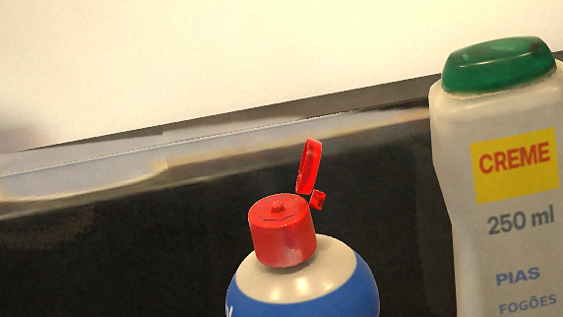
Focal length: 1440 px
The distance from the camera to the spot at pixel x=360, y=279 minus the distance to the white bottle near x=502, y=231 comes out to -10.0 cm.
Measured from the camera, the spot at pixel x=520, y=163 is 69.1 cm away.
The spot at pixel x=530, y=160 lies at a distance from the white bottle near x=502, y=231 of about 4.0 cm.
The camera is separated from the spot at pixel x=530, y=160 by 69.1 cm.
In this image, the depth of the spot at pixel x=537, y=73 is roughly 68.0 cm.
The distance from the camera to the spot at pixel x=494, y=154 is 68.7 cm.
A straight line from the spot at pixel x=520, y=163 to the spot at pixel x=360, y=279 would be 12.6 cm long.
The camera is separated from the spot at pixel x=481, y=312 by 73.3 cm.
